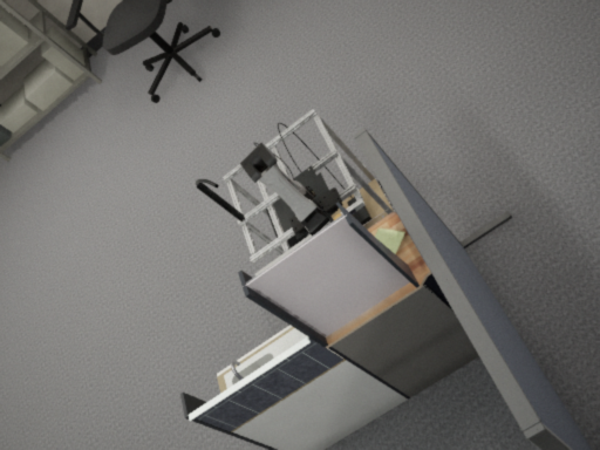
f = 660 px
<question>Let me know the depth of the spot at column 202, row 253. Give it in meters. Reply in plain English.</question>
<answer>From the look of it, the spot at column 202, row 253 is 3.44m from the camera.</answer>
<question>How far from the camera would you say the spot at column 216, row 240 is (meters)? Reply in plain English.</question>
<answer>From the viewpoint of this photo, the spot at column 216, row 240 is 3.43m away.</answer>
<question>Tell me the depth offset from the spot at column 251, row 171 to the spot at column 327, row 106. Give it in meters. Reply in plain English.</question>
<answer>Subtracting the depth of the spot at column 251, row 171 from that of the spot at column 327, row 106 gives 1.53m.</answer>
